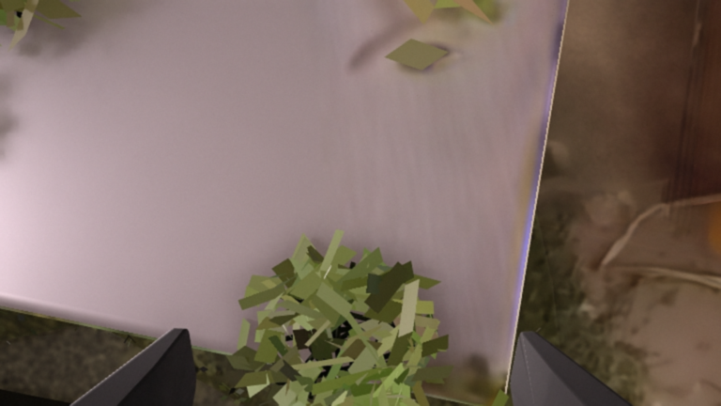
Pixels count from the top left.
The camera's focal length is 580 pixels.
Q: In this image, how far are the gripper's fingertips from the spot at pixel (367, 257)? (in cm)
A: 2.6 cm from the fingertips.
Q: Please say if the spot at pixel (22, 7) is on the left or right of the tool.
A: My answer: left.
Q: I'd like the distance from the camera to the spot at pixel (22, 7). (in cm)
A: Around 14.5 cm.
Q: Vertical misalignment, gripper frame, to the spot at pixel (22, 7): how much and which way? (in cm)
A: Approximately 5.0 cm up.
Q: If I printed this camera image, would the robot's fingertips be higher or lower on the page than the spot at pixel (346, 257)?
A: In the camera image, the robot's fingertips appear lower than the spot at pixel (346, 257).
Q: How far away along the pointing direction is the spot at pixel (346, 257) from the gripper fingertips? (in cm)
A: 3.5 cm.
